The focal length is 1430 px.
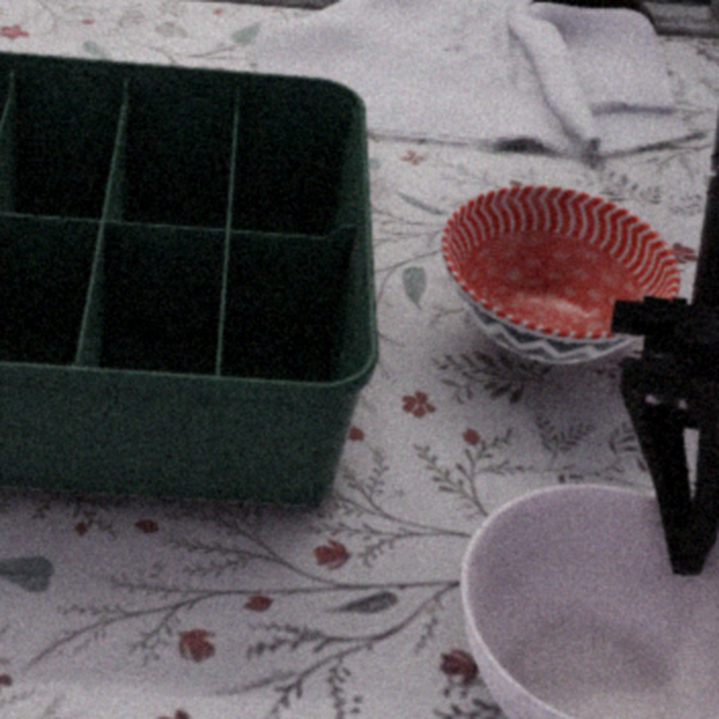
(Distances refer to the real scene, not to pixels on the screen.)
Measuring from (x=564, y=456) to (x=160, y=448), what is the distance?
0.198 m

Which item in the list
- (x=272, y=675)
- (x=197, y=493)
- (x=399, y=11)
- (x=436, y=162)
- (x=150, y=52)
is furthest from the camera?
(x=399, y=11)

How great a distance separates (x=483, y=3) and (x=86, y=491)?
51.6cm

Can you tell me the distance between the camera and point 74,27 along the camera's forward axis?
0.919m

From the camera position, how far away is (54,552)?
0.604m

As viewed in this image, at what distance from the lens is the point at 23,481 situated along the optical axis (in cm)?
61.8

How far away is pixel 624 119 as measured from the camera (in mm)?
903

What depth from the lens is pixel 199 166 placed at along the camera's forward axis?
77.1cm

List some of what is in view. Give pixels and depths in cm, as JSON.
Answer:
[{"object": "white bowl", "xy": [605, 591], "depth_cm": 59.6}, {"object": "dark green box", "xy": [131, 317], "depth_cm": 69.9}, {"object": "white cloth", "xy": [448, 5], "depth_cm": 99.1}]

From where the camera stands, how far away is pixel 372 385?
0.703 m

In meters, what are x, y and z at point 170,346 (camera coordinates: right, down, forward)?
(-0.093, -0.007, 0.702)

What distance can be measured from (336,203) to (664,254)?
0.174m

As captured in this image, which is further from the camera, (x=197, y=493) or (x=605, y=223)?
(x=605, y=223)

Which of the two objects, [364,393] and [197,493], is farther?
[364,393]

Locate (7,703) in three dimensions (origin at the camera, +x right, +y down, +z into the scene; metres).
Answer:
(-0.135, 0.132, 0.548)

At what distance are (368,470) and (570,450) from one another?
10.0 centimetres

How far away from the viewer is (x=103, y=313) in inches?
27.12

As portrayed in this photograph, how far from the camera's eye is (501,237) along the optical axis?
75.2 centimetres
